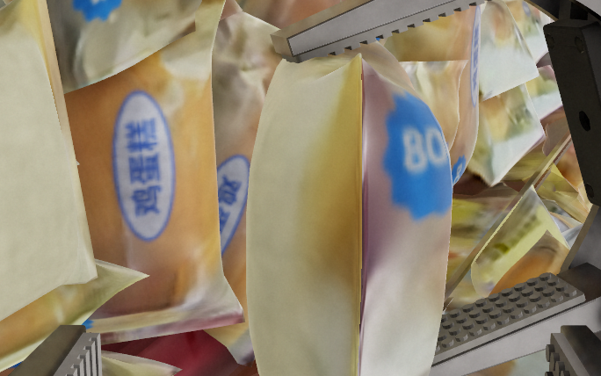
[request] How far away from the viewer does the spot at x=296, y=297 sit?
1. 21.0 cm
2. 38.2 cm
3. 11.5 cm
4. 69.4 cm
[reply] 1
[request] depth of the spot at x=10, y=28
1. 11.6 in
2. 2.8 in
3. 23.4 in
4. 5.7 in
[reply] 1
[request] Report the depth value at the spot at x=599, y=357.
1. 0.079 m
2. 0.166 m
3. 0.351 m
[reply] 2
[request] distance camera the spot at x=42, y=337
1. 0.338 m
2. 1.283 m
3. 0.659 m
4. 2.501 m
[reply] 1
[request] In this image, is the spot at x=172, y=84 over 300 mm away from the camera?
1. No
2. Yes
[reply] 2
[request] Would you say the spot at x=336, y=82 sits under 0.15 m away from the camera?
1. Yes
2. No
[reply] 2
